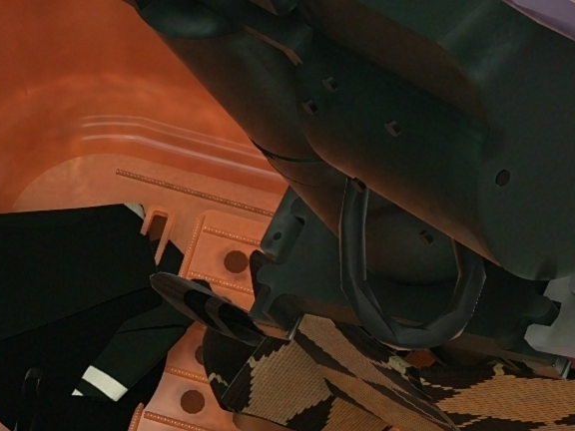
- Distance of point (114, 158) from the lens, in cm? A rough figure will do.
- 84 cm or so.
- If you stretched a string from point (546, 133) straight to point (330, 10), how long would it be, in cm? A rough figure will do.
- Straight line: 5 cm.
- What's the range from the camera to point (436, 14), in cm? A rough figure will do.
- 46 cm, roughly.
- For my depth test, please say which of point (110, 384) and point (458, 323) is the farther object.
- The farther one is point (110, 384).
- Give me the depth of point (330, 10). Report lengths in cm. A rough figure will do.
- 49 cm, roughly.
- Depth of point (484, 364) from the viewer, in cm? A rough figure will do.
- I'd estimate 66 cm.
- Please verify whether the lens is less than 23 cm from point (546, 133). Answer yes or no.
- No.
